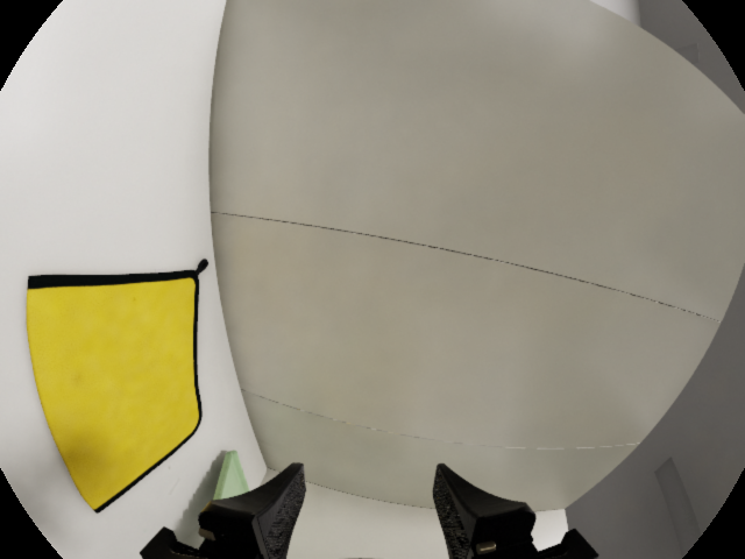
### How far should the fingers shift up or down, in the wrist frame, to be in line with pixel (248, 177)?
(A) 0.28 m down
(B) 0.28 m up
(B) 0.28 m up

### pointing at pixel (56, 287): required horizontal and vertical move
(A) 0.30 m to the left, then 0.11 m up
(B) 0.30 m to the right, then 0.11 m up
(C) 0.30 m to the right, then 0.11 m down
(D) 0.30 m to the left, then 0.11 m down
(A) 0.30 m to the left, then 0.11 m up

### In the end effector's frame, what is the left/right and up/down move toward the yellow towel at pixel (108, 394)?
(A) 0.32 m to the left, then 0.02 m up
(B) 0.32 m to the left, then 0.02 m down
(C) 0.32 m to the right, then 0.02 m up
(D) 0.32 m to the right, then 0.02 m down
(B) 0.32 m to the left, then 0.02 m down

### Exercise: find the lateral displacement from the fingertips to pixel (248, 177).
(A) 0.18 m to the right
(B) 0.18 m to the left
(B) 0.18 m to the left

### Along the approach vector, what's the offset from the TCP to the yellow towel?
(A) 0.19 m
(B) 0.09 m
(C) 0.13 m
(B) 0.09 m

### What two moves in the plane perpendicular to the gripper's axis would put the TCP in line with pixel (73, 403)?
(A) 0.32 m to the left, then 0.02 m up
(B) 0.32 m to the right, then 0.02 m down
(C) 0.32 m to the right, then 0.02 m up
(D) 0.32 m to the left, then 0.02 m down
(D) 0.32 m to the left, then 0.02 m down

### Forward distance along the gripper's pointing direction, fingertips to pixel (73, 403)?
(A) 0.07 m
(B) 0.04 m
(B) 0.04 m

